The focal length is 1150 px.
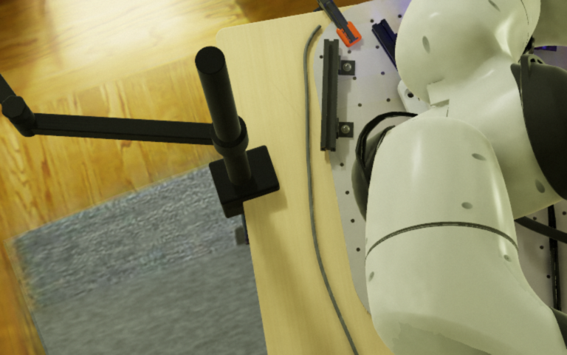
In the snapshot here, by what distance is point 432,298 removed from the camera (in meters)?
0.768

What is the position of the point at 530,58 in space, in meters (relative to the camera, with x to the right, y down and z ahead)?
(0.199, -0.096, 0.924)

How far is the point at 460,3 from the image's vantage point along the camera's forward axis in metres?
0.953

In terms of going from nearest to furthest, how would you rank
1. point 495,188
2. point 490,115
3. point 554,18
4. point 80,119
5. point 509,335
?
point 509,335 → point 495,188 → point 490,115 → point 554,18 → point 80,119

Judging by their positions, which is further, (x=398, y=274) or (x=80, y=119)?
(x=80, y=119)

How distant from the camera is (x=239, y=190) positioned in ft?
4.867

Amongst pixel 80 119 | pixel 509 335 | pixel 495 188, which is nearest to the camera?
pixel 509 335

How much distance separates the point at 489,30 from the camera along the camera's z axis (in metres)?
0.945

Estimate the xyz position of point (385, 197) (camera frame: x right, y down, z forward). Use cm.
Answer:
(7.3, 1.4, 82.3)

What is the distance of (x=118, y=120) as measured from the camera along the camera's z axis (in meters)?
1.321

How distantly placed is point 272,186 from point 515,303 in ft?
2.435

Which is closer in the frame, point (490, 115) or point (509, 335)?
point (509, 335)

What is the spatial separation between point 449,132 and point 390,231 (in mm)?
89

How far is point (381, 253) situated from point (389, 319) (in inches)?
1.87

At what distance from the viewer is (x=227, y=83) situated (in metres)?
1.142

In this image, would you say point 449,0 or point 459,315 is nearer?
point 459,315

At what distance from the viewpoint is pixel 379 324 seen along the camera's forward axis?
0.802 m

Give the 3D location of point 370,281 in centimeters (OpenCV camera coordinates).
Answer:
(6.1, 7.3, 81.1)

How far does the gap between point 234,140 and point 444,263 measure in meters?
0.561

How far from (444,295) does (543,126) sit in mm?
186

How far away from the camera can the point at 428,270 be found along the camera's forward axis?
0.776m

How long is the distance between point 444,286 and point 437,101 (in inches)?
9.00

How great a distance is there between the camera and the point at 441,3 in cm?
95.6
